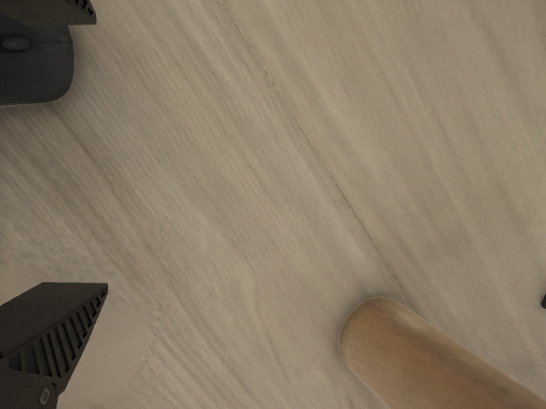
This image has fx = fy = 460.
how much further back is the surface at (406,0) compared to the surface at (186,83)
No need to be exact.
Approximately 0.04 meters.
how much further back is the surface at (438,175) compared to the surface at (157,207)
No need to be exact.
Approximately 0.07 meters.
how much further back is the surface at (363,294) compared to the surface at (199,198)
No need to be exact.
Approximately 0.06 meters.
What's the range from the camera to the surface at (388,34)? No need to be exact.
Approximately 0.31 meters.
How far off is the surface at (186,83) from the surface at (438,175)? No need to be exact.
Approximately 0.20 meters.
